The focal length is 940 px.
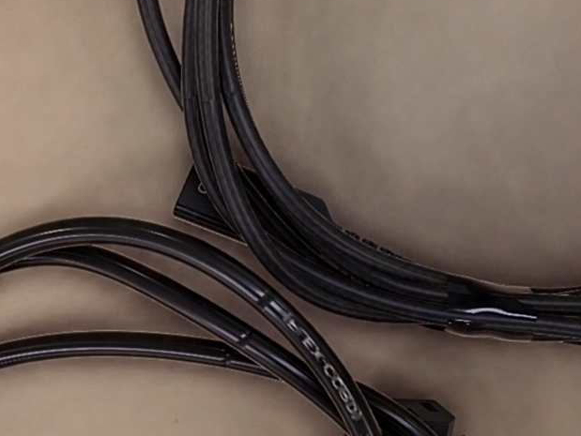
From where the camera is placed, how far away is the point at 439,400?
23.0 cm

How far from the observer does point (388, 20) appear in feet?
0.745

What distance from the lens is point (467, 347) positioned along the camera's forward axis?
230mm

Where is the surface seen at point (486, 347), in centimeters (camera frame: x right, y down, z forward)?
(4.8, 3.2, 22.9)

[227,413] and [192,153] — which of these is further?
[227,413]

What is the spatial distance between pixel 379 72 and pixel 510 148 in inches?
1.45

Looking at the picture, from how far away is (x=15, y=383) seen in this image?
0.236 m

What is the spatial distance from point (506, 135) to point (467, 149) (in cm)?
1.0

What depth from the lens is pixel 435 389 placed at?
0.230 meters

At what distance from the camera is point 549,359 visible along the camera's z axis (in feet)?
0.750

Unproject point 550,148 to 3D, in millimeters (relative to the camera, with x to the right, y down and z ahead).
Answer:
(63, -17, 226)

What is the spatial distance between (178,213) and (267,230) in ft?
0.072

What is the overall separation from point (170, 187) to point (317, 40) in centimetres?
5.1

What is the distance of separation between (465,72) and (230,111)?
0.203 feet

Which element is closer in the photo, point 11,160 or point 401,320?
point 401,320

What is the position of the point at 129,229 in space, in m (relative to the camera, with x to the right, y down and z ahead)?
(-0.034, 0.002, 0.200)

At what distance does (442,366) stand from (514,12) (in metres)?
0.088

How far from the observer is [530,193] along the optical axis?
0.744 feet

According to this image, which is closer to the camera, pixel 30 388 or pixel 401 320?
pixel 401 320

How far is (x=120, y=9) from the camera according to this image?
23.1 centimetres

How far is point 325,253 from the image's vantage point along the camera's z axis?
8.24 inches
